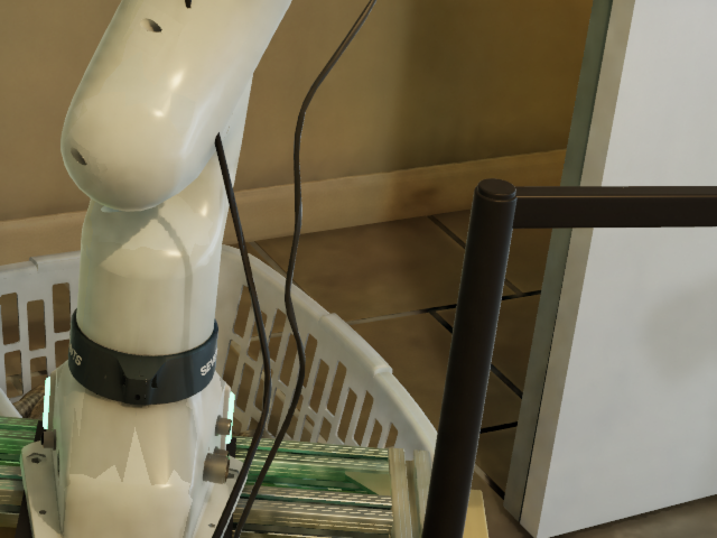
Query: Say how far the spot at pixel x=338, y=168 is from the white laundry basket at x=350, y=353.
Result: 0.84 metres
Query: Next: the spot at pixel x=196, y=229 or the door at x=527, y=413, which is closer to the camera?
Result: the spot at pixel x=196, y=229
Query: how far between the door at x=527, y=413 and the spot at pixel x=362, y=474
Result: 0.66 metres
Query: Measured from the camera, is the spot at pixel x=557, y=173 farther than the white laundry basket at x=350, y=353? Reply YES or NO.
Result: YES
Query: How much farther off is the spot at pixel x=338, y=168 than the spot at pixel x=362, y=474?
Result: 1.32 metres
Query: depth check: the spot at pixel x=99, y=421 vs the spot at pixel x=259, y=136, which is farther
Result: the spot at pixel x=259, y=136
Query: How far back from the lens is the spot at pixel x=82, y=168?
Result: 1.52 metres
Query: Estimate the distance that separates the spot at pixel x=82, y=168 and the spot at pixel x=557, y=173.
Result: 1.91 metres
